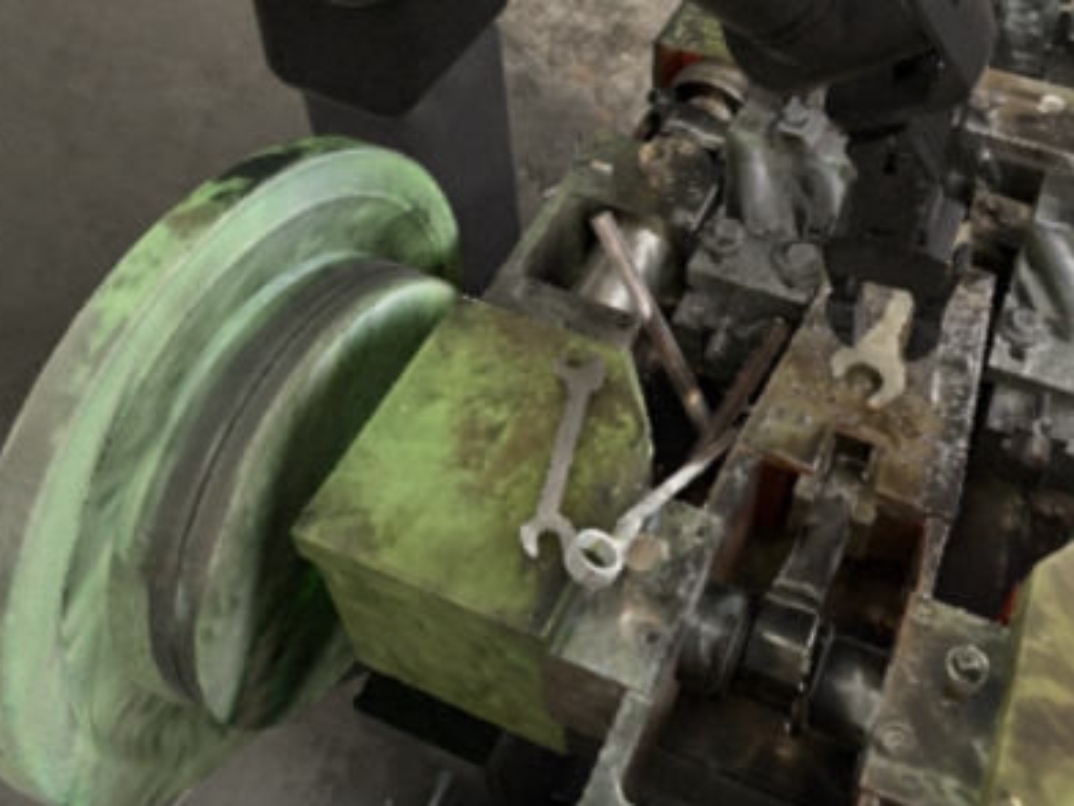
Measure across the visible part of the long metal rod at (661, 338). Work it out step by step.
True span ≈ 19.9 cm
Opposite edges: (599, 214), (706, 427)
Apparent span = sqrt((706 - 599)^2 + (427 - 214)^2) = 238 px
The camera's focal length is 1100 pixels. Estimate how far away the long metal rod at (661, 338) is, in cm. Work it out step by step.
Depth = focal length * true span / apparent span = 1100 * 19.9 / 238 = 92.0 cm
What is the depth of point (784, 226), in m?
1.007
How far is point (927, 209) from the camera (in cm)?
72.0
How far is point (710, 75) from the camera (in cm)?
112.7
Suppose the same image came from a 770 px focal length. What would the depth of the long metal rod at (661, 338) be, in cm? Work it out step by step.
Depth = focal length * true span / apparent span = 770 * 19.9 / 238 = 64.4 cm
